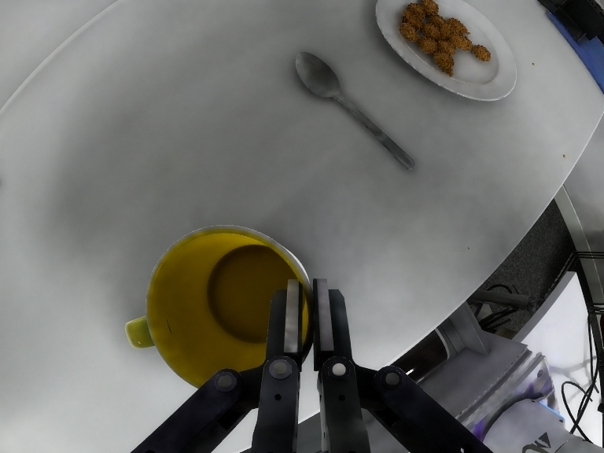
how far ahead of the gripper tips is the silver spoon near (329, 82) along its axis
About 0.194 m
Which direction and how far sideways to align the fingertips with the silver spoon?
0.024 m right
